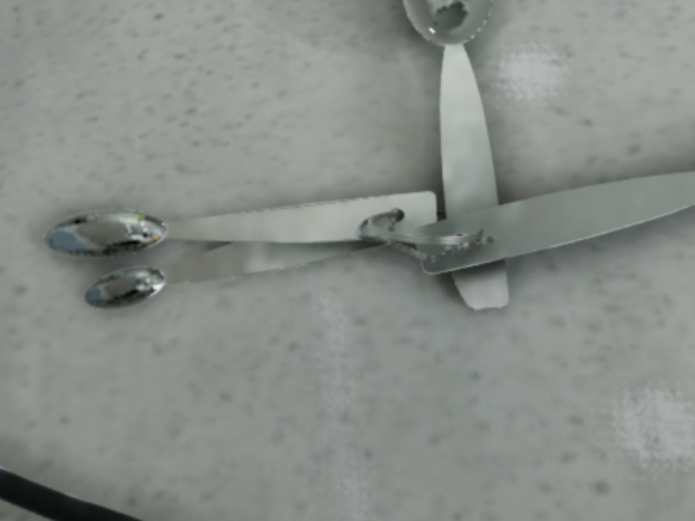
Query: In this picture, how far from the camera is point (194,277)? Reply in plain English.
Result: Its depth is about 9.5 in.
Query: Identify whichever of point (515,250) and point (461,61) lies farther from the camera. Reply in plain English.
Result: I'd go with point (461,61).
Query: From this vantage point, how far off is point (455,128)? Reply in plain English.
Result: It's about 9.7 in away.
